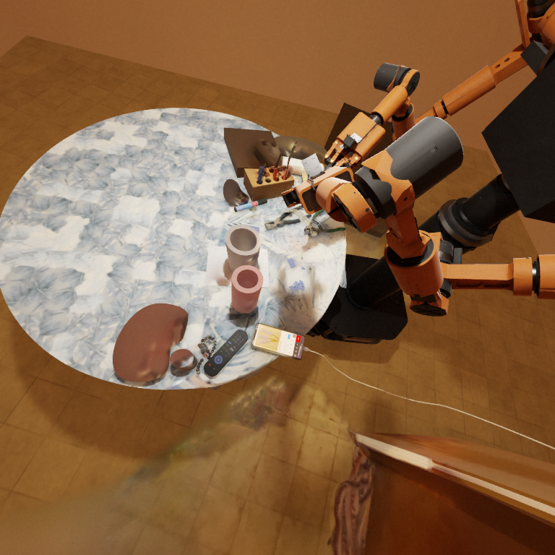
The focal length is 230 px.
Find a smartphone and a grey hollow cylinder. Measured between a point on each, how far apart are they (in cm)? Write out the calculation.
Smartphone: pixel (294, 349), depth ≈ 69.1 cm
Grey hollow cylinder: pixel (235, 238), depth ≈ 69.6 cm
Offset across the image ≈ 37.9 cm
Depth offset = 69.6 - 69.1 = 0.5 cm
Straight-line distance = √(offset across the image² + depth offset²) = √(37.9² + 0.5²) = 37.9 cm
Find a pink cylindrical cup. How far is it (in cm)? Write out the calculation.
Pixel: (244, 274)
Opposite edges: (231, 285), (260, 293)
Size in pixels = √((260 - 231)² + (293 - 285)²) = 30 px
Actual size ≈ 8.2 cm
Distance = focal length × actual size / size in pixels = 230 × 8.2 / 30 = 62.9 cm
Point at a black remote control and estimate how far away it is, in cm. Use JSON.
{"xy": [225, 357], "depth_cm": 64.0}
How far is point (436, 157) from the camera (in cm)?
18.5
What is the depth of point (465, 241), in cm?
65.3
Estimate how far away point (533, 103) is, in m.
0.480
